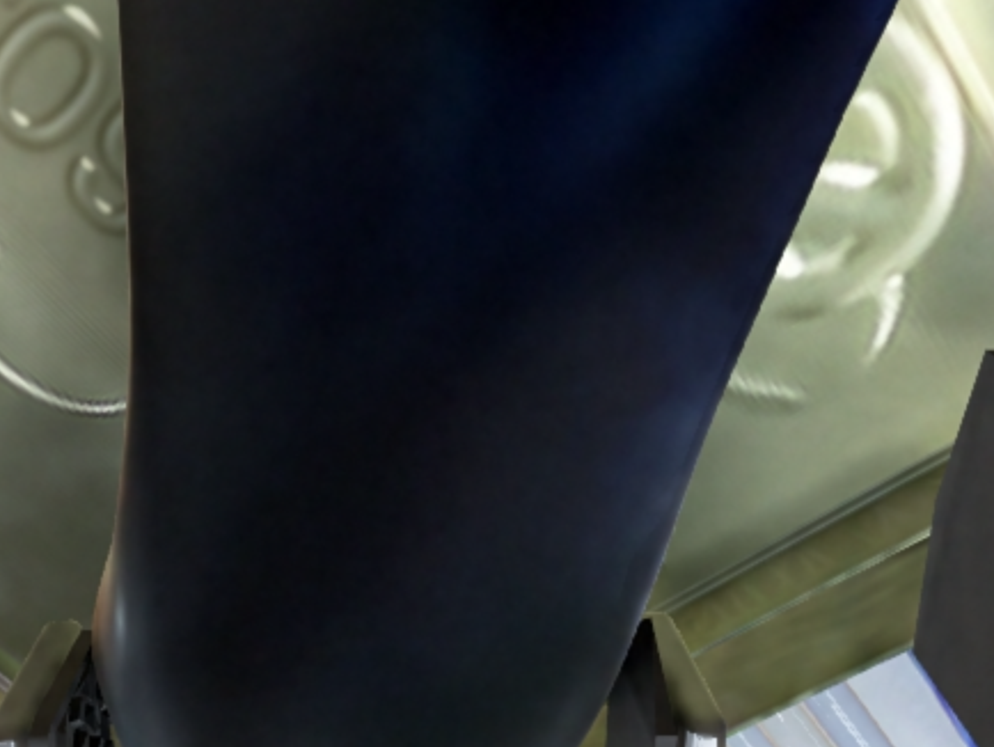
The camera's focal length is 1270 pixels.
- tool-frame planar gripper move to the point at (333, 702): 0 cm left, 2 cm down
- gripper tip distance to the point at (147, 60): 3 cm
